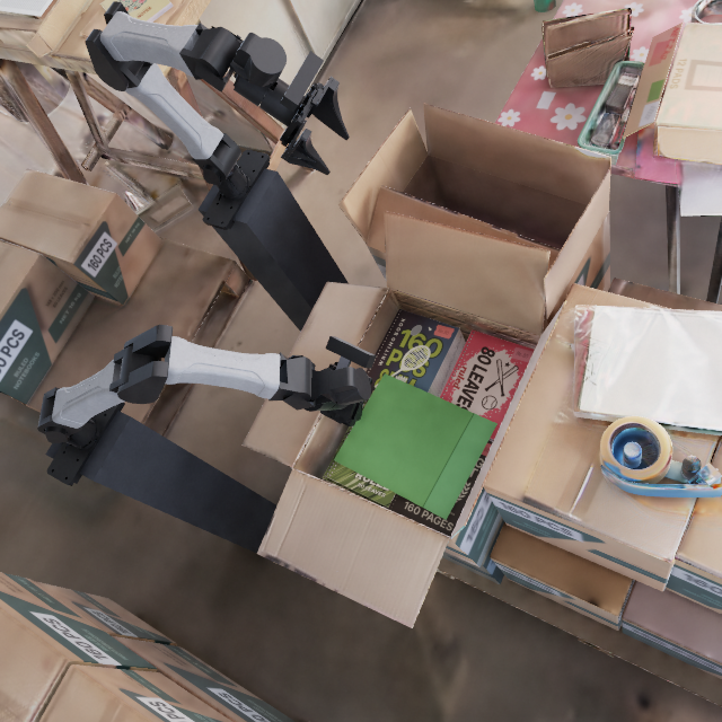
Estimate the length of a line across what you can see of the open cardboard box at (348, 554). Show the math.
Physical size ~ 16.9 cm
Edges: (333, 590), (372, 504)
Size in the image = sqrt((372 - 333)**2 + (590 - 504)**2) = 94 px
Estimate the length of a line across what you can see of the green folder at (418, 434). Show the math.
Physical size ~ 20.6 cm
Edges: (390, 489), (439, 397)
Size in the image = sqrt((439 - 390)**2 + (489 - 397)**2) = 104 px
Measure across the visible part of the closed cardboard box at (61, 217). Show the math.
Physical size ~ 52.4 cm
Edges: (13, 188), (146, 269)
Size in the image = sqrt((146 - 13)**2 + (269 - 188)**2) = 156 px
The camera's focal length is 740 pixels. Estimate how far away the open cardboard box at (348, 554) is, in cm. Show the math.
Depth = focal length * physical size / size in the image = 740 * 16.9 / 94 = 133.0 cm
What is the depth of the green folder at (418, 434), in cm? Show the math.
Depth = focal length * physical size / size in the image = 740 * 20.6 / 104 = 146.6 cm
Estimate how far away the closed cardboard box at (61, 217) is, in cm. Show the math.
Depth = focal length * physical size / size in the image = 740 * 52.4 / 156 = 248.6 cm
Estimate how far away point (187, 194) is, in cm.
286.3
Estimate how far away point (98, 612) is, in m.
1.840
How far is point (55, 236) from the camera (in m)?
2.358
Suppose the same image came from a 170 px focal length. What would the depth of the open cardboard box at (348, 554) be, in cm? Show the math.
Depth = focal length * physical size / size in the image = 170 * 16.9 / 94 = 30.6 cm
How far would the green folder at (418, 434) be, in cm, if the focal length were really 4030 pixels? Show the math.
Depth = focal length * physical size / size in the image = 4030 * 20.6 / 104 = 798.2 cm
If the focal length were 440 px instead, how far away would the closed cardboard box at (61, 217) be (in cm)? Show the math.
Depth = focal length * physical size / size in the image = 440 * 52.4 / 156 = 147.8 cm
